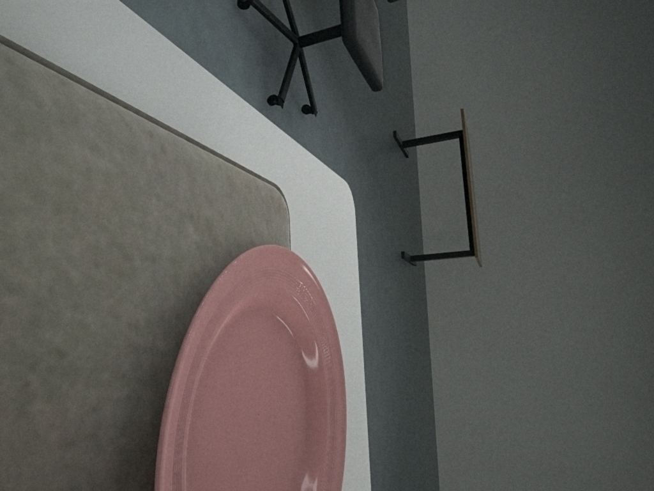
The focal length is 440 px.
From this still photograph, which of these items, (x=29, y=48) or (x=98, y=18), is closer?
(x=29, y=48)

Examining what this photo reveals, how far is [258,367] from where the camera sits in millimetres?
256

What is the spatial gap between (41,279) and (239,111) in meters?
0.257

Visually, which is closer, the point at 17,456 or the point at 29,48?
the point at 17,456

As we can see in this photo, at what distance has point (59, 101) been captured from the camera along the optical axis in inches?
6.20

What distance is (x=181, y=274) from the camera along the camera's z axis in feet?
0.678

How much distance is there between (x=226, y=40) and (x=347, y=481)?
1682 millimetres

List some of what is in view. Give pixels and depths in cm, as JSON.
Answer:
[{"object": "pink plate", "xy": [246, 377], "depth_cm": 24.3}]

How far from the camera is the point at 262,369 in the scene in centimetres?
26.0

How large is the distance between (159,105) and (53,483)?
0.216 m

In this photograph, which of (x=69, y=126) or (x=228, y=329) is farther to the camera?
(x=228, y=329)

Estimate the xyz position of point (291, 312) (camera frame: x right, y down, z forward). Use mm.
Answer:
(-23, 44, 285)

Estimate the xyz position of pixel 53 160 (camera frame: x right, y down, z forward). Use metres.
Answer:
(-0.095, -0.030, 0.152)

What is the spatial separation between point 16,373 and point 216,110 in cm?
24.9

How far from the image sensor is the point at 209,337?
192 millimetres

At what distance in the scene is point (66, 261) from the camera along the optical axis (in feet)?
0.500

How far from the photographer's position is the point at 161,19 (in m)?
1.383

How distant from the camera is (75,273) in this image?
15.5 centimetres
